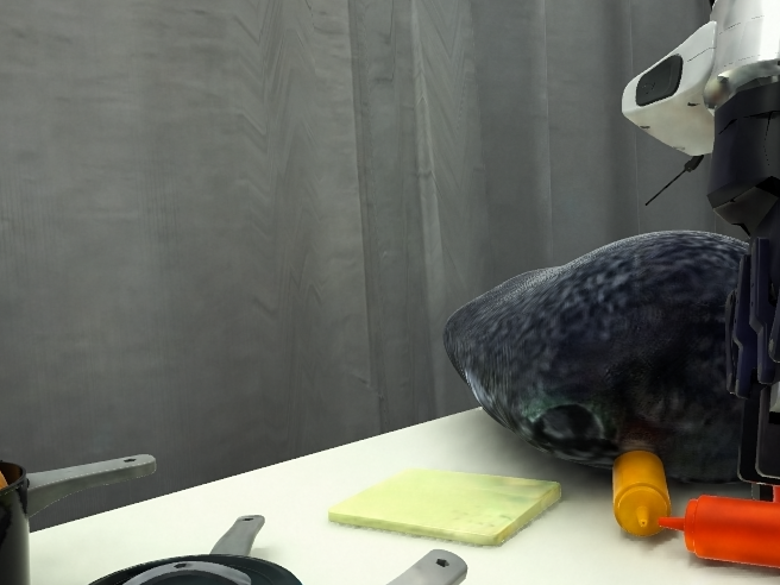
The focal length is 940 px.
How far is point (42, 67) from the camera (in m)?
0.923
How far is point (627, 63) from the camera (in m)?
1.753
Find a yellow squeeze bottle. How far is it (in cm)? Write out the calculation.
Position in the image: (642, 490)
Opposite edges: (613, 494), (668, 492)
Size in the image = √((668 - 613)² + (494 - 492)²) = 55 px
True size ≈ 3.4 cm
Depth = focal length · true size / size in the image = 940 · 3.4 / 55 = 58.1 cm
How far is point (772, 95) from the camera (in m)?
0.426
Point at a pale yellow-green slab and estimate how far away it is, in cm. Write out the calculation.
Position in the image: (502, 501)
Opposite edges: (352, 496), (537, 515)
Size in the image = √((537 - 352)² + (515 - 496)²) = 186 px
True size ≈ 13.9 cm
Depth = focal length · true size / size in the image = 940 · 13.9 / 186 = 70.2 cm
